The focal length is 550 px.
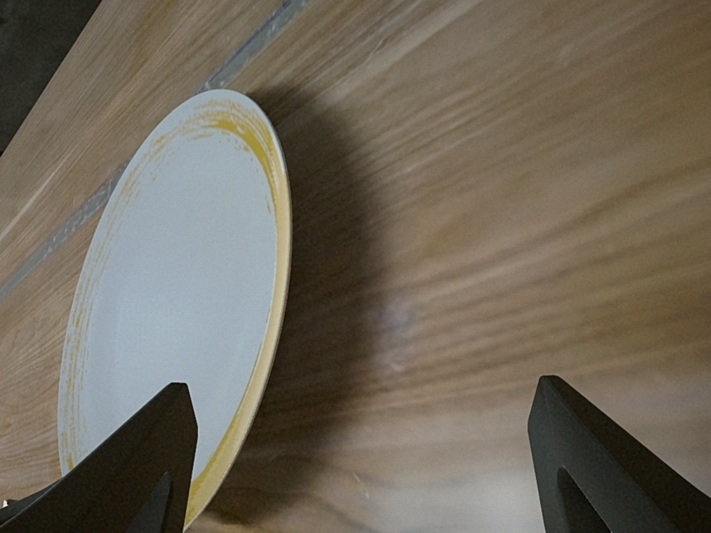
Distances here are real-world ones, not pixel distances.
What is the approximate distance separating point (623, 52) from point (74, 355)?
1.252ft

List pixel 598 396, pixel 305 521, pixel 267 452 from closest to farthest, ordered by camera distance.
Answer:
pixel 598 396, pixel 305 521, pixel 267 452

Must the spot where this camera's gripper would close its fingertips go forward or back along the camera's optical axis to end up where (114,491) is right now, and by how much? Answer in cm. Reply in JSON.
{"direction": "back", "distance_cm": 3.1}

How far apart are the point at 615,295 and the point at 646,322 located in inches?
0.48

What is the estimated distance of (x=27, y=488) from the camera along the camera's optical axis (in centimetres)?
55.3

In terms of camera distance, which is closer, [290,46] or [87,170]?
[290,46]

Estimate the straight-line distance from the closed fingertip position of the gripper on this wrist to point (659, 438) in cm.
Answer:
10.7

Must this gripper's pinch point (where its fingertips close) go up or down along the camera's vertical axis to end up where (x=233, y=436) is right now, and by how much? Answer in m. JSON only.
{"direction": "down", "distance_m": 0.049}

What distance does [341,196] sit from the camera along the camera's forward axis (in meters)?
0.276

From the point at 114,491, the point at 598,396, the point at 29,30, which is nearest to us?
the point at 114,491

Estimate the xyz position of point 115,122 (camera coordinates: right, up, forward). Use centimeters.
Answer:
(-23.5, 14.1, 53.8)

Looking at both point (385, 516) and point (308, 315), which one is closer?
point (385, 516)

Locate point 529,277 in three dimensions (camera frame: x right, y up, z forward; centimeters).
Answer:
(6.2, -0.4, 19.5)

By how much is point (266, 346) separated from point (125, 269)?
191 millimetres

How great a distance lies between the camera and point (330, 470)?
0.251 metres

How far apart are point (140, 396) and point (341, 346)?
0.143 meters

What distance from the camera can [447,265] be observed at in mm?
222

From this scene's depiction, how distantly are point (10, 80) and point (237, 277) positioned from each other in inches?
26.88

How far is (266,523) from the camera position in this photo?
278mm

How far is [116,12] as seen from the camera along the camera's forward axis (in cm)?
59.3

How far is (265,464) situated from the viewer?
0.937 ft

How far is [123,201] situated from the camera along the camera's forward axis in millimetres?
397

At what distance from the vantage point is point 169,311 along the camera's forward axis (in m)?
0.325

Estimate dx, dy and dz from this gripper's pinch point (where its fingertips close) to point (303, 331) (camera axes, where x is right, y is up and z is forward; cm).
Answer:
(-2.7, -0.8, 18.0)

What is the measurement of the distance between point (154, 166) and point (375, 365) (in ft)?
0.749

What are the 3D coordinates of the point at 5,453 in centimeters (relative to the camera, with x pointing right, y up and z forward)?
(-39.8, -21.3, 62.7)

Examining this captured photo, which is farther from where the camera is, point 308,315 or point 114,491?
point 308,315
